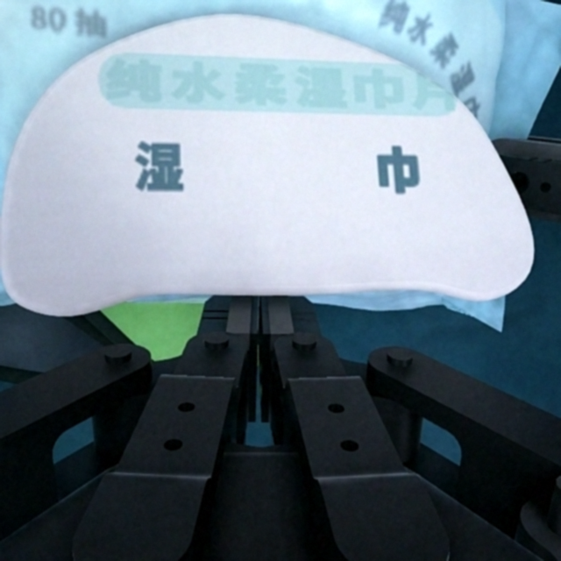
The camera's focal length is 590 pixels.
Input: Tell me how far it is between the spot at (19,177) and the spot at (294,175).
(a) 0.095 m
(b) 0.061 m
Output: (b) 0.061 m
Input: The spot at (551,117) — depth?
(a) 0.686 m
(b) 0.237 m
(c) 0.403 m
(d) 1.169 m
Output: (b) 0.237 m
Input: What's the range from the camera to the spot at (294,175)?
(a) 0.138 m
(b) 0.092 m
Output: (a) 0.138 m
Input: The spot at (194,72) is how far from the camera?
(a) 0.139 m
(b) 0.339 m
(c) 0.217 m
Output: (a) 0.139 m
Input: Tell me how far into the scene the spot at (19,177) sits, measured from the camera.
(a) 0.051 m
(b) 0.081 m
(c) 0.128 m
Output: (c) 0.128 m
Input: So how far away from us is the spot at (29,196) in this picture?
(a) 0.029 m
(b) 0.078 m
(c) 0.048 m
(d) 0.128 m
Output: (d) 0.128 m
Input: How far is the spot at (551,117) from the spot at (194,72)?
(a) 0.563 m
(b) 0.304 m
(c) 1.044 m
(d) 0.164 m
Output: (d) 0.164 m
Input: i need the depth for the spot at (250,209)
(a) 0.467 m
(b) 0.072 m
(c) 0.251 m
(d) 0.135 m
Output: (d) 0.135 m
